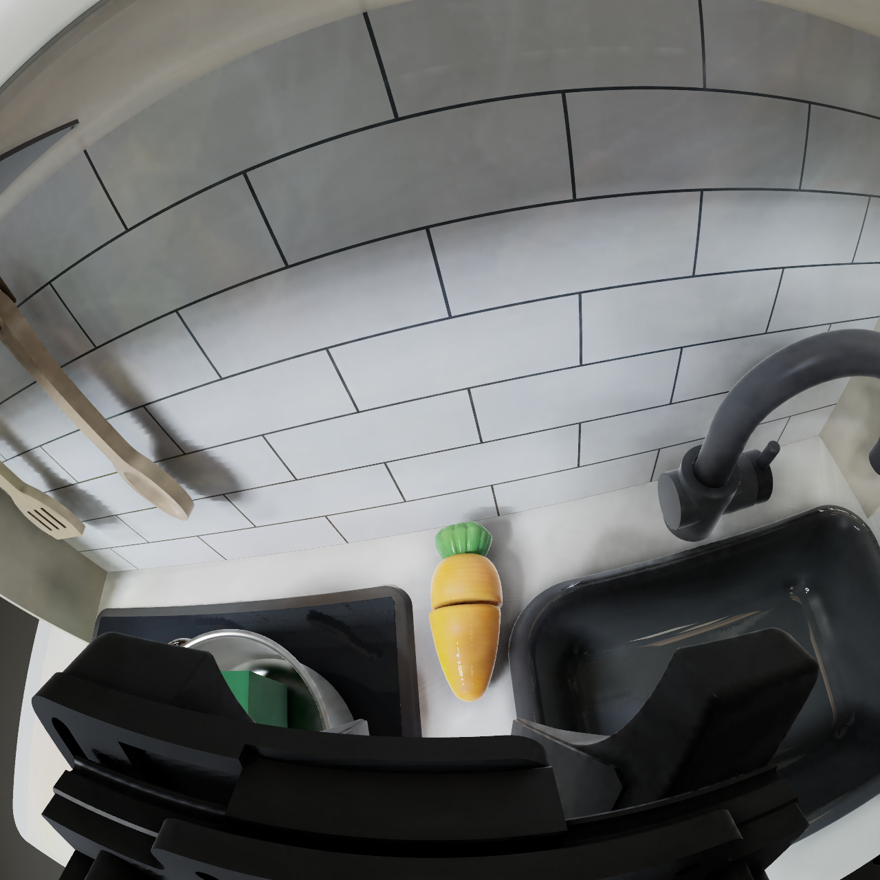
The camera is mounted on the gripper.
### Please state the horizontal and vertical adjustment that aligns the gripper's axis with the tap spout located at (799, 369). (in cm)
Right 13.8 cm and up 12.6 cm.

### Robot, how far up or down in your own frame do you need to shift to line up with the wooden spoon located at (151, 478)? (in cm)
Up 7.2 cm.

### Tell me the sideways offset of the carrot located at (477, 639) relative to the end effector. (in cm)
Right 1.8 cm.

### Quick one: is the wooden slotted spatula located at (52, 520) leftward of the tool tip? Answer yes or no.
Yes.

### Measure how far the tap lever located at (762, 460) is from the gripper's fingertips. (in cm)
20.2 cm.

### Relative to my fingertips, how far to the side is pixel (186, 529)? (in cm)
Left 16.6 cm.

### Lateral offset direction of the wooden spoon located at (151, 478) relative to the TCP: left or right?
Left.

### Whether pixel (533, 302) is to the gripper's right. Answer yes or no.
Yes.

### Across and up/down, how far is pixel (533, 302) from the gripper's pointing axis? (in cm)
Right 3.5 cm and up 14.3 cm.

